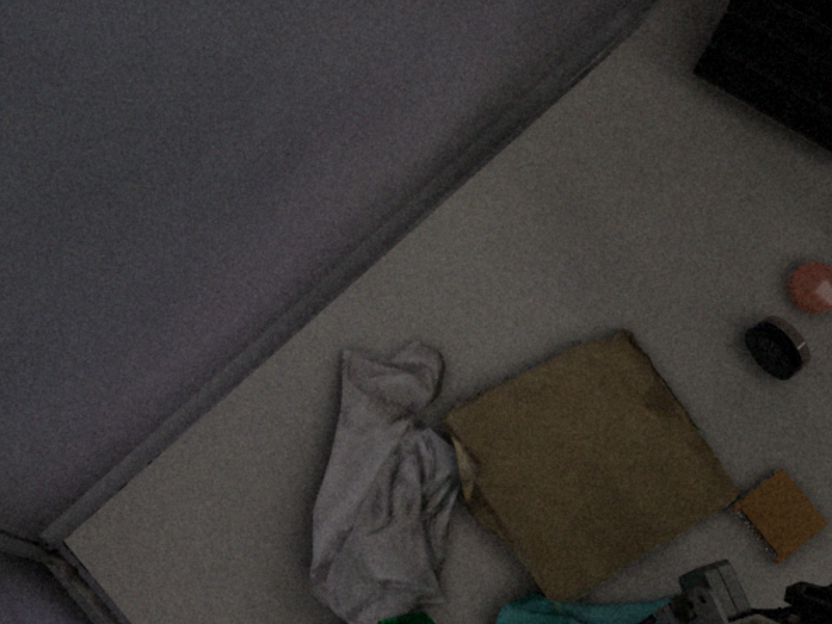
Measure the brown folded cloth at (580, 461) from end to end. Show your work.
Actual size ≈ 24.0 cm
Edges: (482, 524), (679, 399)
Size in pixels = sqrt((679 - 482)^2 + (524 - 399)^2) = 233 px
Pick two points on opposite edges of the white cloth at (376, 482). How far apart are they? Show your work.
Actual size ≈ 13.6 cm
Edges: (324, 475), (457, 493)
Size in pixels = sqrt((457 - 324)^2 + (493 - 475)^2) = 134 px
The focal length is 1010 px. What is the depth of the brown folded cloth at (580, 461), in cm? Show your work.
Depth = focal length * actual size / size in pixels = 1010 * 24.0 / 233 = 104.0 cm
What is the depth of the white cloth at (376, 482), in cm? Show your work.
Depth = focal length * actual size / size in pixels = 1010 * 13.6 / 134 = 102.5 cm
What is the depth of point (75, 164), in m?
0.613
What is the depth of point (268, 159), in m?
0.811
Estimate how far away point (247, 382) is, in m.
1.051
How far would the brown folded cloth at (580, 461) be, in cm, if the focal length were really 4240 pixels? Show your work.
Depth = focal length * actual size / size in pixels = 4240 * 24.0 / 233 = 436.7 cm
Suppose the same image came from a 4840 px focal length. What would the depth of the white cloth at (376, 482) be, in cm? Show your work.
Depth = focal length * actual size / size in pixels = 4840 * 13.6 / 134 = 491.2 cm
